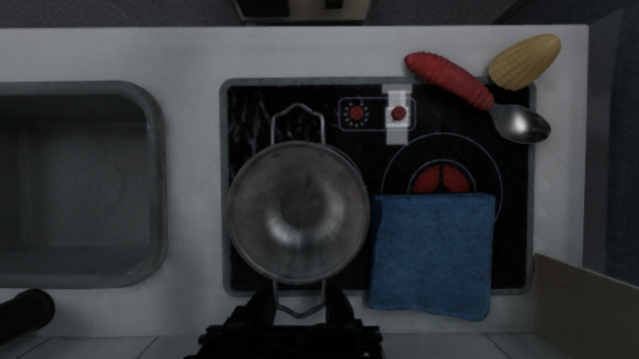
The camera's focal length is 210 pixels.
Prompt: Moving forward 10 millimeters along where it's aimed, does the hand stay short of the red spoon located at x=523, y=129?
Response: yes

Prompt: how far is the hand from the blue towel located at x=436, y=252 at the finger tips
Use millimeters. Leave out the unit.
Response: 118

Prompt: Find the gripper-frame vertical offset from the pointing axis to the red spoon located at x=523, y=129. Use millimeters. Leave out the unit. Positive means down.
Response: -130

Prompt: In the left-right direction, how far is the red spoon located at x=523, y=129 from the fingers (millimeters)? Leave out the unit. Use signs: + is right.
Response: 190

